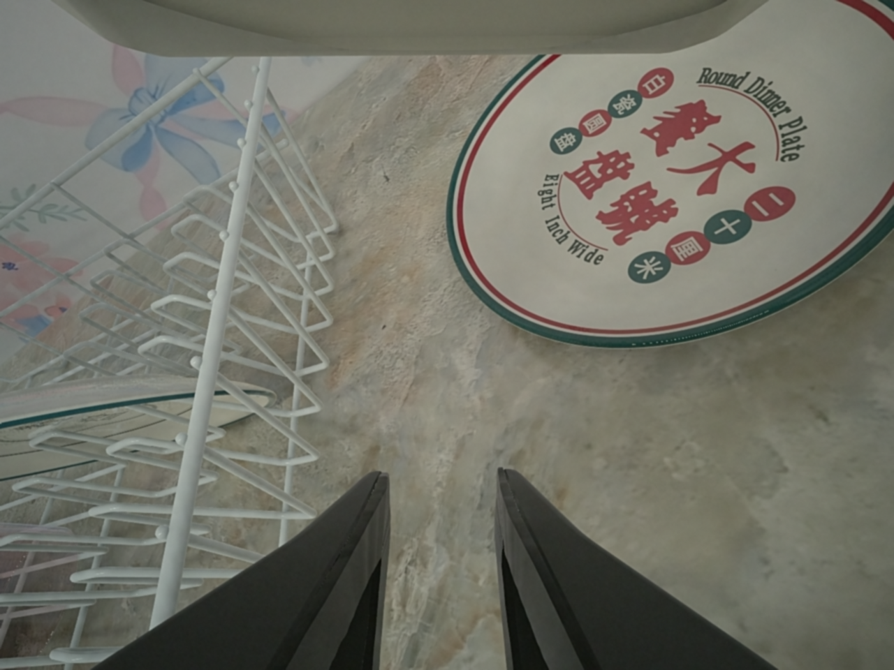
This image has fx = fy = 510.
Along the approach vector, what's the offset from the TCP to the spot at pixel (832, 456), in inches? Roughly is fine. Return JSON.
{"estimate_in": 2}
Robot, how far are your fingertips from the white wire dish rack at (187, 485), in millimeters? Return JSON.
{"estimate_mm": 78}
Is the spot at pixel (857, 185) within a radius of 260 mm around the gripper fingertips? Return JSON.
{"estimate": true}
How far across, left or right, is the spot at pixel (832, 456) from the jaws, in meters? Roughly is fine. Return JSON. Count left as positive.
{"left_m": -0.13}
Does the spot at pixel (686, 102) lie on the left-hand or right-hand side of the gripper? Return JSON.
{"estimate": "right"}
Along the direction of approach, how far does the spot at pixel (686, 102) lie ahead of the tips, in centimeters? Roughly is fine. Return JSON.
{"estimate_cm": 18}
